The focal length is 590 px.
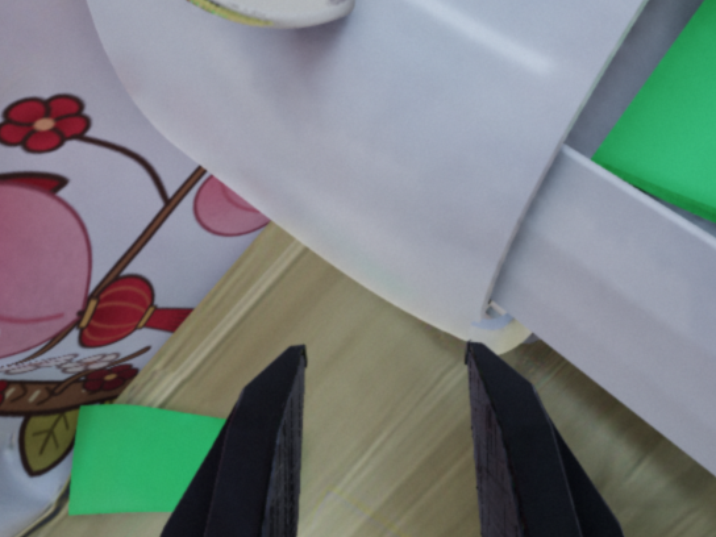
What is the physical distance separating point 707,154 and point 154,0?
13.5 cm

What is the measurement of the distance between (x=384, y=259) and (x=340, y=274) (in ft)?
0.657

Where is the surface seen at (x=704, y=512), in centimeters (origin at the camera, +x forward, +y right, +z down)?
(27.0, 16.0, 11.3)

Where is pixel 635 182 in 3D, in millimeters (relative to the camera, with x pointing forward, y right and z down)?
(135, 64, -20)

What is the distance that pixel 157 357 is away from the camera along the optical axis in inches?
15.08

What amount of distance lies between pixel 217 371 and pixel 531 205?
0.288 meters

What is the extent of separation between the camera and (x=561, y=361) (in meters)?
0.301

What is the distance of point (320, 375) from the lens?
1.128 ft

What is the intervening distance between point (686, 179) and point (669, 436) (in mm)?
56

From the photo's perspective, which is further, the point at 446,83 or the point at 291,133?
the point at 291,133

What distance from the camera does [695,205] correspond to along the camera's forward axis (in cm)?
12.8

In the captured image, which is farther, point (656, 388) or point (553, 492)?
point (656, 388)

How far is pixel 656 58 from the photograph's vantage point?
0.462ft

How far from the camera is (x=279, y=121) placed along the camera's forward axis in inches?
5.47

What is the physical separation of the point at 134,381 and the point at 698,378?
350 mm

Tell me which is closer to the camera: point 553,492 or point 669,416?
point 553,492

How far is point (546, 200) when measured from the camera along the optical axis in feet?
0.375

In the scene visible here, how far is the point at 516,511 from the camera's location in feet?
0.246

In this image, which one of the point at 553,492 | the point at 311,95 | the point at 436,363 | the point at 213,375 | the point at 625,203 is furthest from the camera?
the point at 213,375

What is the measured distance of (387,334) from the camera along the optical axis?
1.097 feet

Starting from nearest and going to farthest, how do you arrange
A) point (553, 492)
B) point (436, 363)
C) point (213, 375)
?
point (553, 492), point (436, 363), point (213, 375)

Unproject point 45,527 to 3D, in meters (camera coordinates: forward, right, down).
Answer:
(0.390, -0.204, 0.169)
